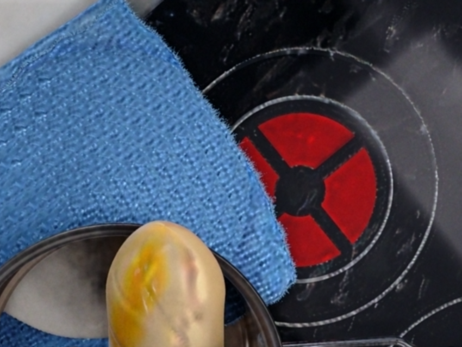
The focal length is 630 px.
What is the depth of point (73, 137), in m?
0.197
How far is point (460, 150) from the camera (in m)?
0.206
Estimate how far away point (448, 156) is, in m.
0.206
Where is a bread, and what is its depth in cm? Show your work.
Location: (169, 342)
Opposite edges: (108, 319), (223, 319)
Span in pixels = 223 - 108 = 115 px
Physical span ≈ 3.0 cm
Distance from the camera = focal length × physical span / span in pixels = 630 × 3.0 / 115 = 16.4 cm
